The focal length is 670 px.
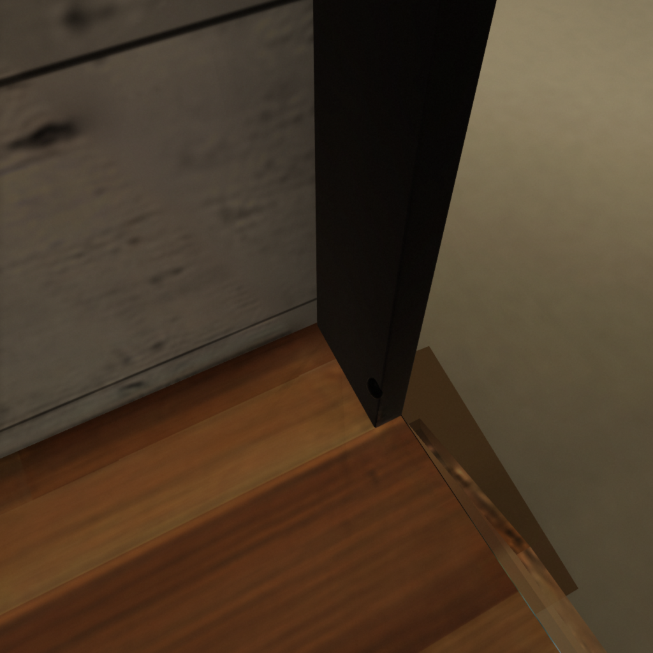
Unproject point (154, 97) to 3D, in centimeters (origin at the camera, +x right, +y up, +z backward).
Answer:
(-3.5, 4.7, -13.6)

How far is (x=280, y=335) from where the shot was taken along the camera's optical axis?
23.2 centimetres

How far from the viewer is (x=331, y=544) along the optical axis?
0.640ft

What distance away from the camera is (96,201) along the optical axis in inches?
5.89

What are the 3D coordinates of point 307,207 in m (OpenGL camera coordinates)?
(-0.005, 0.033, -0.186)

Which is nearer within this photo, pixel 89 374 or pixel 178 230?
pixel 178 230

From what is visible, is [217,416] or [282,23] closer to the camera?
[282,23]

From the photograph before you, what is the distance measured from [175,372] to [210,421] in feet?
0.065

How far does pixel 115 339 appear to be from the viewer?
19.1cm

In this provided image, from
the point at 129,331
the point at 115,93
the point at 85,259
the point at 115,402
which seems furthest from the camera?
the point at 115,402

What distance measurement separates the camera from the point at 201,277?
0.616 feet

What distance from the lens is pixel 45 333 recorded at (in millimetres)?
175

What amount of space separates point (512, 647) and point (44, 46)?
0.180 m

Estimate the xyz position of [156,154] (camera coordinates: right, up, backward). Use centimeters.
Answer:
(-3.7, 3.8, -14.8)

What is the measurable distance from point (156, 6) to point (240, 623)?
15.3 cm

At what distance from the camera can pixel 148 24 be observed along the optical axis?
12.4cm

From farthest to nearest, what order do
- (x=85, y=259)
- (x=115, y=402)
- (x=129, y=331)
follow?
(x=115, y=402)
(x=129, y=331)
(x=85, y=259)

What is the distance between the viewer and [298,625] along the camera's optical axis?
7.20 inches

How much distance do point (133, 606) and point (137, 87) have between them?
0.449 feet

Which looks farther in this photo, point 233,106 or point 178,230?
point 178,230

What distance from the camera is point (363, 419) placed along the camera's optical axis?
0.217m

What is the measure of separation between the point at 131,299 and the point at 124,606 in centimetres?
8.5

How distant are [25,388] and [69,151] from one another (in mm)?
81
